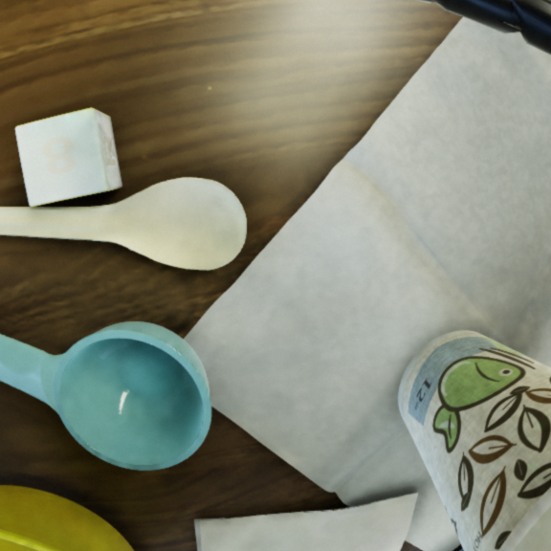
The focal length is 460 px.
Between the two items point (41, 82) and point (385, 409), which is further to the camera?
point (385, 409)

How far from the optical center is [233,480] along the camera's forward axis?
0.719ft

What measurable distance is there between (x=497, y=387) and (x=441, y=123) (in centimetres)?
11.0

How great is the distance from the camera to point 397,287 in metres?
0.201

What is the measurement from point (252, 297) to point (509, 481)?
0.397 feet

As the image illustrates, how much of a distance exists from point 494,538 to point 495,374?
2.53 inches

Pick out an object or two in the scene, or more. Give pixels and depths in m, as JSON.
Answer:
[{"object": "toy block", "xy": [55, 144], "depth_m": 0.139}, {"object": "cream spoon", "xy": [175, 216], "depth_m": 0.179}, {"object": "teal scoop", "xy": [107, 401], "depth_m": 0.189}, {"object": "paper cup", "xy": [530, 497], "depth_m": 0.107}, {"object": "white napkin", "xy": [335, 543], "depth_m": 0.236}]

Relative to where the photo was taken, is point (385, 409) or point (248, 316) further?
point (385, 409)

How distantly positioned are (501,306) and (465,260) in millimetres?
35

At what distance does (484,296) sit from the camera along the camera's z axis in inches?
8.35

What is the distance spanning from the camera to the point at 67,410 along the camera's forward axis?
166 mm

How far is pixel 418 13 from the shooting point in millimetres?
175

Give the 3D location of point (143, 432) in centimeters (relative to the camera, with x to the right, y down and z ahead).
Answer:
(-5.6, 6.9, 18.8)

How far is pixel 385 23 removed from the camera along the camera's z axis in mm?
174

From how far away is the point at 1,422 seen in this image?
192 millimetres

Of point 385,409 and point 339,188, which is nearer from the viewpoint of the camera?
point 339,188

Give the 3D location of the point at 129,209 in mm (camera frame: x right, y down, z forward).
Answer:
(-55, -25, 169)

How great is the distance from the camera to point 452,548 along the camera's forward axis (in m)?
0.262
